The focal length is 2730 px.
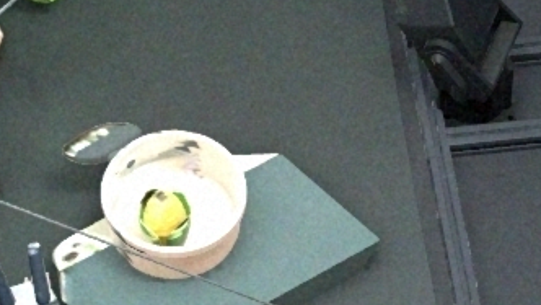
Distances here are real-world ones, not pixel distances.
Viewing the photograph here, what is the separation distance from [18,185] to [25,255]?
0.249ft

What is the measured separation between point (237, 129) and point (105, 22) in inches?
6.95

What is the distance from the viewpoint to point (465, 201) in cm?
240.8

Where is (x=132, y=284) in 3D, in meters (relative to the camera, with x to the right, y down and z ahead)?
(-0.117, 0.112, 2.322)

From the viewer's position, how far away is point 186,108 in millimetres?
2474

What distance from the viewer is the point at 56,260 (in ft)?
7.700

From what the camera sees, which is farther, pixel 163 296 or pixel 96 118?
pixel 96 118

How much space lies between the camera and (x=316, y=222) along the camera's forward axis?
2354 mm

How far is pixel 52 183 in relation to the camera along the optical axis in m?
2.427

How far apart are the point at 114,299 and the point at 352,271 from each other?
208 millimetres

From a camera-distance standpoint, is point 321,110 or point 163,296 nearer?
point 163,296

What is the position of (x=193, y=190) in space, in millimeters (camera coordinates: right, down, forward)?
(-67, 33, 2374)

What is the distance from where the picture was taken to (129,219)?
2.355 m

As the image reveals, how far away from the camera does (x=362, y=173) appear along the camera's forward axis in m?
2.426

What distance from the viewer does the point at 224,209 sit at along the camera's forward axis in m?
2.363

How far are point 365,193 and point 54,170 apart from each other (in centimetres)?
27.9

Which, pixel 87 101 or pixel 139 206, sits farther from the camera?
pixel 87 101
